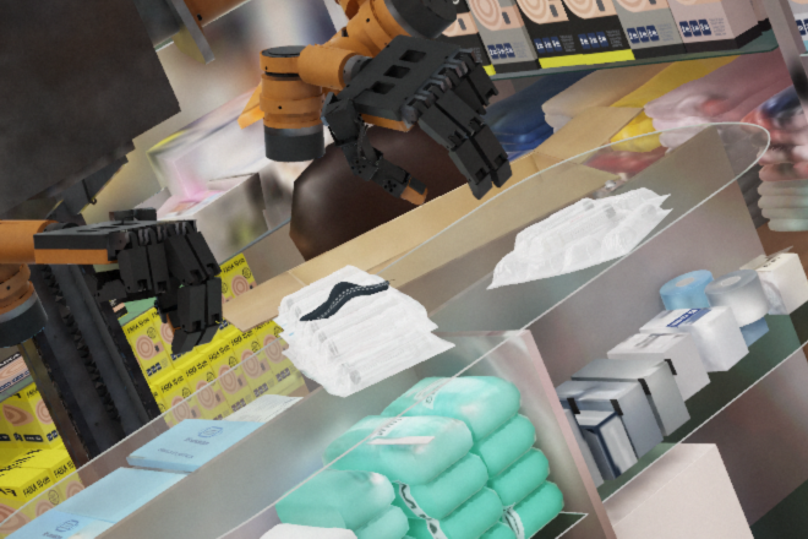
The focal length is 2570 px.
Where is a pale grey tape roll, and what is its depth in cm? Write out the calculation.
Pixel: (741, 299)
Edge pixels: (717, 306), (763, 289)
Span in the image = sqrt((763 - 717)^2 + (306 - 289)^2) = 49 px
Actual span ≈ 6.6 cm
Distance = focal length * actual span / span in the image = 2570 * 6.6 / 49 = 346.2 cm
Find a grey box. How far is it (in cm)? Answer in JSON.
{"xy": [633, 422], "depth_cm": 314.9}
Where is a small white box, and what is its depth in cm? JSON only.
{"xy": [778, 283], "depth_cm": 341.2}
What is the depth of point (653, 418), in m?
3.17
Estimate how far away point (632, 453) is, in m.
3.14
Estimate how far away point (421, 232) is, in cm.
451.6
